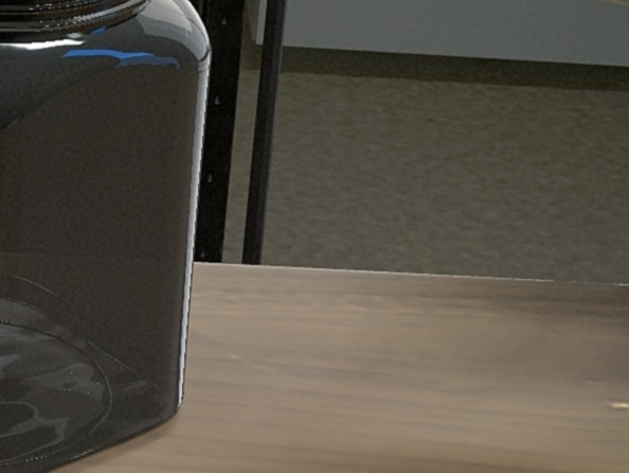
Assess if the spot at <282, 28> is at a larger distance from the camera than the spot at <318, 408>. Return a boolean.
true
How distant is the spot at <604, 444> from the spot at <232, 317>?
approx. 10.2 cm
How far off is the spot at <604, 444> from whoever took this picture?
approx. 69.5 cm
Distance of the spot at <277, 277> from the lens?
approx. 75.5 cm
Estimate how far from the lens the spot at <254, 310> is.
approx. 73.8 cm
Tell me the distance from the viewpoint to the spot at <294, 329>.
approx. 73.1 cm
How much distance separates the camera from the spot at <232, 317>?
approx. 73.3 cm
How far is the spot at <318, 408> to the spot at <254, 310>?
approx. 4.9 cm
